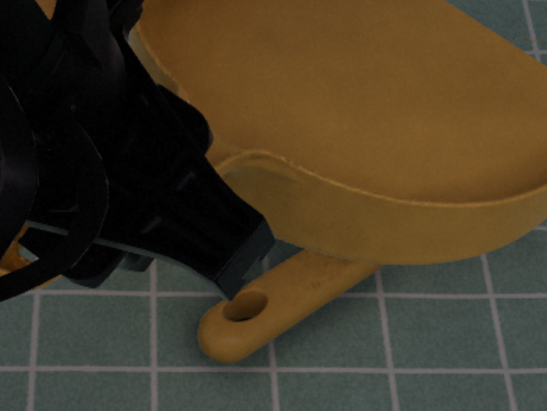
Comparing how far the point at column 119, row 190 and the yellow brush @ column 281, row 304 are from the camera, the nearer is the point at column 119, row 190.
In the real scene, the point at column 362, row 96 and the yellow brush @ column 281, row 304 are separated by 3.7 inches, point to point.
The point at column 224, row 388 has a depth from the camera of 24.4 inches.
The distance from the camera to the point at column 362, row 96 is 23.2 inches.
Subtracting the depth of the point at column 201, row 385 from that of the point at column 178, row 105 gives -8.0 inches.
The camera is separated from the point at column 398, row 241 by 20.7 inches.
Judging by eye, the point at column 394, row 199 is 20.0 inches from the camera.
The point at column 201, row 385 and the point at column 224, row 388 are 0.4 inches apart.
